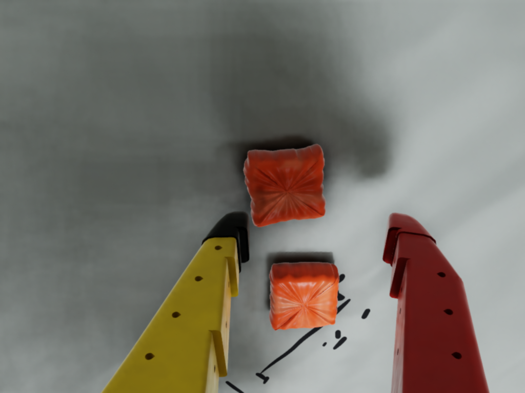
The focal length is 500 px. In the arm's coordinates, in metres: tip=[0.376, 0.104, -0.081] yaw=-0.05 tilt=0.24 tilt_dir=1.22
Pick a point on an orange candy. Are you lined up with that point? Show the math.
Orange candy: at (297, 188)
Going straight down, the gripper lands at: (297, 210)
Offset right in the image ≈ 0.000 m
Offset up in the image ≈ 0.007 m
Image right, in the arm's axes = (cos(yaw), sin(yaw)) = (cos(-0.05), sin(-0.05)) = (0.999, -0.050)
Image up, in the arm's axes = (-sin(yaw), cos(yaw)) = (0.050, 0.999)
Move = offset right · image right + offset up · image up = 0.000 · (0.999, -0.050) + 0.007 · (0.050, 0.999) = (0.000, 0.007) m
Target = tip + move = (0.376, 0.104) + (0.000, 0.007) = (0.376, 0.111) m
Distance to move = √(0.000² + 0.007²) = 0.007 m
Lined up (within 0.02 m)? 0.007 < 0.02, so yes
